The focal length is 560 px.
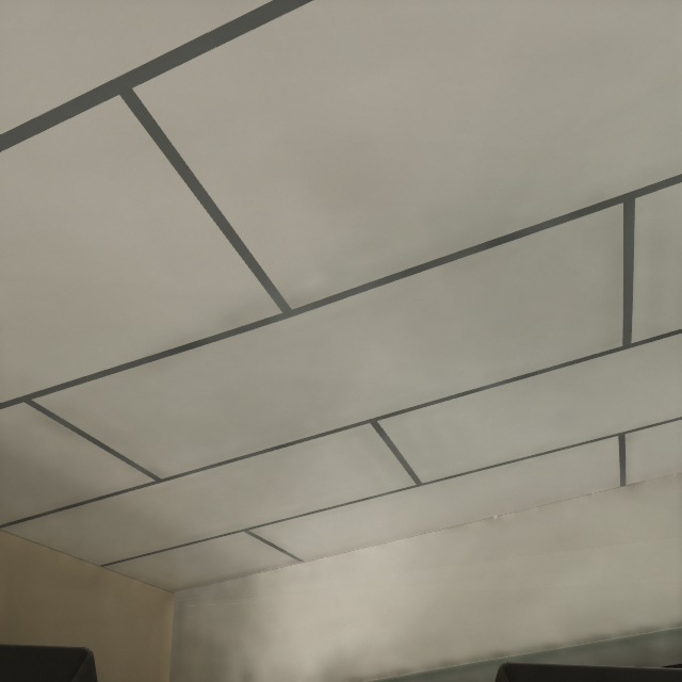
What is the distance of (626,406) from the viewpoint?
0.12 metres

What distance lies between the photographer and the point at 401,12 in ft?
0.17

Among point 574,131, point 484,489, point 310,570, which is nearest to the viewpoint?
point 574,131

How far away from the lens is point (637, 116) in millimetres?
65

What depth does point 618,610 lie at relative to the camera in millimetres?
141

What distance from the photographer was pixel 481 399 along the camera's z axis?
0.11 m

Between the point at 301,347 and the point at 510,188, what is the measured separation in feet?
0.13

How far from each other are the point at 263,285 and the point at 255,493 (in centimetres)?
7.1

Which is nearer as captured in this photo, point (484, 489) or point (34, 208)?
point (34, 208)

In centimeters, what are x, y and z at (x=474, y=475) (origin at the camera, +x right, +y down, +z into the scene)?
(3.3, 3.4, 14.0)

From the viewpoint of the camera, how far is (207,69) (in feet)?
0.18

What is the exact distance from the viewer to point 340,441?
0.12 meters

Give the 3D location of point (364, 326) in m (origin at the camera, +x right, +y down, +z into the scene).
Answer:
(0.004, -0.002, 0.089)

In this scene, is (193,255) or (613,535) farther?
(613,535)

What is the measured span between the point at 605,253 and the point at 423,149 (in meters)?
0.04

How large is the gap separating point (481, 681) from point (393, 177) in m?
0.13

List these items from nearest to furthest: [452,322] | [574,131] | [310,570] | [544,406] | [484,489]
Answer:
[574,131]
[452,322]
[544,406]
[484,489]
[310,570]

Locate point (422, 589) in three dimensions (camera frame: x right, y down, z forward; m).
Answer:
(0.023, 0.071, 0.160)

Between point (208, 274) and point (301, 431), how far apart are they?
0.153ft

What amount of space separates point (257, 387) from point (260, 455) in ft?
0.09

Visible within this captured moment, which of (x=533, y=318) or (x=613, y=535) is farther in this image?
(x=613, y=535)

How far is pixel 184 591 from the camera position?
187 millimetres

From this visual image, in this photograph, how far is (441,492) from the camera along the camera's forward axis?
0.15 metres
